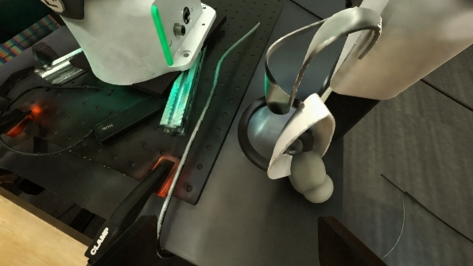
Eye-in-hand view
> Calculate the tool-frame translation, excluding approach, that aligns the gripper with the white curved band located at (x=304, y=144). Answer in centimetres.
6.1 cm to the right / 3.0 cm up
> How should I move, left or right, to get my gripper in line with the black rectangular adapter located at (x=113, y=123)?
Left
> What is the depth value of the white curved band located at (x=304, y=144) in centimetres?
16.2 cm
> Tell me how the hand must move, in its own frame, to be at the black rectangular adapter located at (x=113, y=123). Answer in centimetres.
15.5 cm to the left / 4.7 cm up / 13.9 cm forward
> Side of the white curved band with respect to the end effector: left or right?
Right
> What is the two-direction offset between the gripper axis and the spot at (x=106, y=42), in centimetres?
14.5 cm to the left / 13.8 cm up
